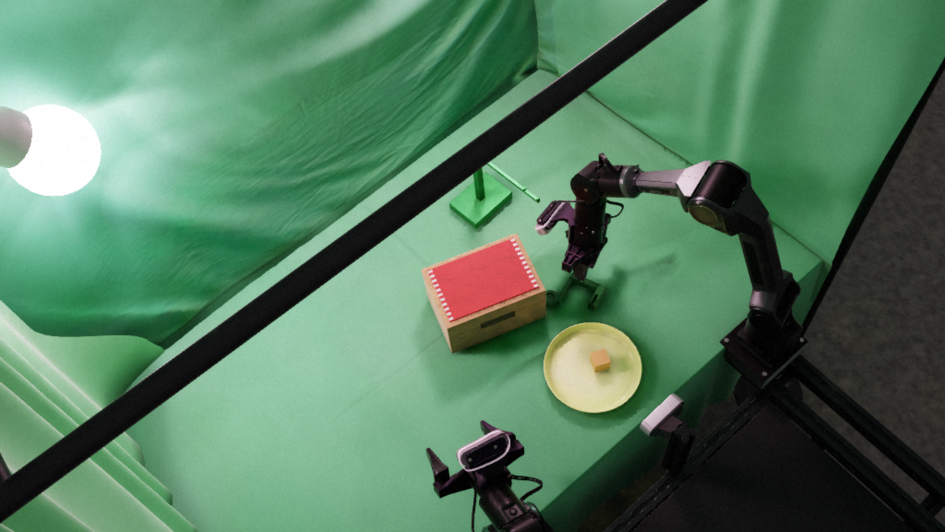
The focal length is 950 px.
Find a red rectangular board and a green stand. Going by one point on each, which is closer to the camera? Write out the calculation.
Red rectangular board: pixel (501, 280), depth ≈ 179.0 cm
Green stand: pixel (475, 212), depth ≈ 198.0 cm
Comparison: 179.0 < 198.0
Closer to the camera: red rectangular board
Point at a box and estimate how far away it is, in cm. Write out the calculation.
Position in the image: (466, 326)
Edges: (434, 312), (536, 272)
Apparent size = √((536 − 434)² + (312 − 272)²) = 110 px
Actual size ≈ 20.6 cm
Depth = focal length × actual size ÷ apparent size = 950 × 20.6 ÷ 110 = 177.9 cm
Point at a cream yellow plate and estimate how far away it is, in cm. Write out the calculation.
Position in the image: (588, 337)
Edges: (559, 333), (626, 401)
Apparent size = √((626 − 559)² + (401 − 333)²) = 95 px
Actual size ≈ 18.1 cm
Depth = focal length × actual size ÷ apparent size = 950 × 18.1 ÷ 95 = 181.0 cm
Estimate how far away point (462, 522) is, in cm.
167.9
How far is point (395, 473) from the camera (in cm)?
173.3
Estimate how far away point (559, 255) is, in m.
1.936
